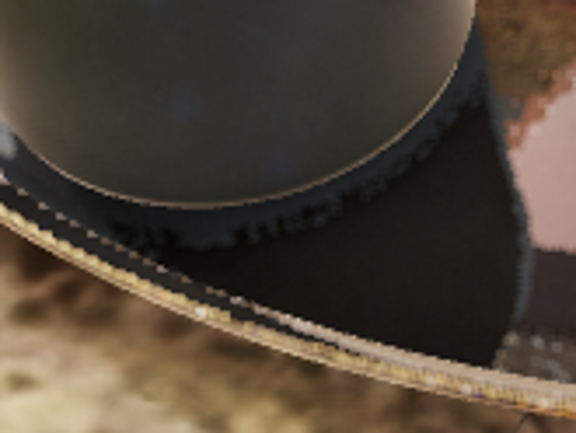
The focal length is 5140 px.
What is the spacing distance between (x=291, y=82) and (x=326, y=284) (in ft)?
0.094

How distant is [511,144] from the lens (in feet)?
2.147

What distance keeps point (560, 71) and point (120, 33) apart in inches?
2.73

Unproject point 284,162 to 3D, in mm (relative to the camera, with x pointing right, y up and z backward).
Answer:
(0, 7, -643)

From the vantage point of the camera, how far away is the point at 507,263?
642 mm

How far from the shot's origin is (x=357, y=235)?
64.8cm

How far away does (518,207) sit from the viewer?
648mm

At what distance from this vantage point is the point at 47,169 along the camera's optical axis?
2.181 ft

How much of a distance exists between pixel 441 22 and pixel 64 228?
2.13 inches

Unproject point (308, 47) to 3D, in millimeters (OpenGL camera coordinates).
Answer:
(3, 21, -627)

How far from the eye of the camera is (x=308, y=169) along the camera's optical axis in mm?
646

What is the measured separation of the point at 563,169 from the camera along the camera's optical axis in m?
0.651

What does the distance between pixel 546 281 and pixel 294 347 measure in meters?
0.038

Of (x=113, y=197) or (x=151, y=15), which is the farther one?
(x=113, y=197)

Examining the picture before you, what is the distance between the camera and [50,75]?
0.634 m

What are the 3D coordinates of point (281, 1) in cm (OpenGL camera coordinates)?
(-0.1, 2.6, -61.8)

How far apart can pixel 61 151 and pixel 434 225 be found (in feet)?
0.158

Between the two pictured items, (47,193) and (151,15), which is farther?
(47,193)

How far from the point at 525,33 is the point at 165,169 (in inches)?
2.17

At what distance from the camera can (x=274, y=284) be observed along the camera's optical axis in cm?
64.5
